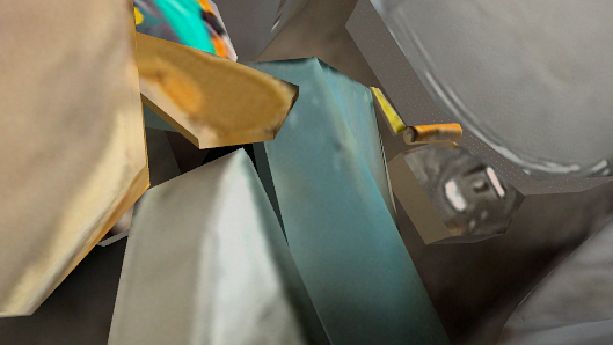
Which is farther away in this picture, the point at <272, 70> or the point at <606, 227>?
the point at <606, 227>

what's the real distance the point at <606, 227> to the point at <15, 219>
27.7cm

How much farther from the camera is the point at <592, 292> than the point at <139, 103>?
13.1cm

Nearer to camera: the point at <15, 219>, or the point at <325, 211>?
the point at <15, 219>

